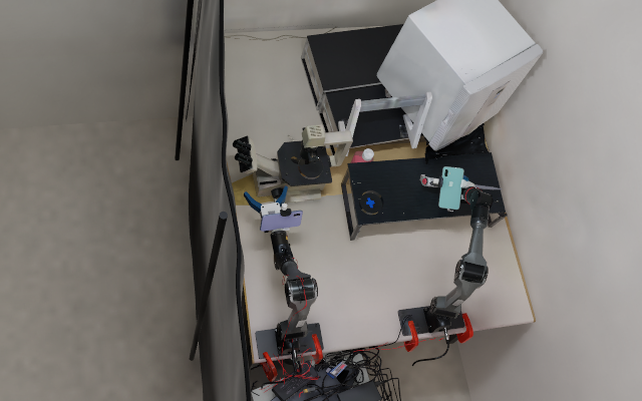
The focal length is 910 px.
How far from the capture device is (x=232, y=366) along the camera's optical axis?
2.69m

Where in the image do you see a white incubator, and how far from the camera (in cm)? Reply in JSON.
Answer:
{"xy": [467, 92], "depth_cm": 308.0}

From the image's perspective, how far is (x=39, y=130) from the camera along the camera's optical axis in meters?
4.22

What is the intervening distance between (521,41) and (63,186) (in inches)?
84.45

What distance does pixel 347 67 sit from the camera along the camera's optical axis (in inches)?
141.64

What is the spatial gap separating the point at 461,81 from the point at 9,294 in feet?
7.03

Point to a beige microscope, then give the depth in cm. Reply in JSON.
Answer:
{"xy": [263, 168], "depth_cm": 331.7}

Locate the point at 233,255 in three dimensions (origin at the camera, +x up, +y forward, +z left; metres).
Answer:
(-0.152, 2.543, 0.244)

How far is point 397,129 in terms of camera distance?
3.53 meters

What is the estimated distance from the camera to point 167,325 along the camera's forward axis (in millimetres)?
3986

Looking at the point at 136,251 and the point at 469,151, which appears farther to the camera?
the point at 136,251

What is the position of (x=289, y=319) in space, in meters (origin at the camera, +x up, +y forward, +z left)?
(-0.400, 3.078, 0.106)

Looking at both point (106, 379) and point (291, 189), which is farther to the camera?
point (106, 379)

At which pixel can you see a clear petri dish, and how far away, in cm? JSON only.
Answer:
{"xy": [375, 205], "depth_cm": 338.4}

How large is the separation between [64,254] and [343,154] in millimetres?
1456

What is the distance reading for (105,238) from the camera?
13.407 feet

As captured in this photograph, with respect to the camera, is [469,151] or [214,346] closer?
[214,346]

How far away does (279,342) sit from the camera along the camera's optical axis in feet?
10.65

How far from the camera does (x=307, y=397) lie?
129.33 inches

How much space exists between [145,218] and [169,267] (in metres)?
0.26
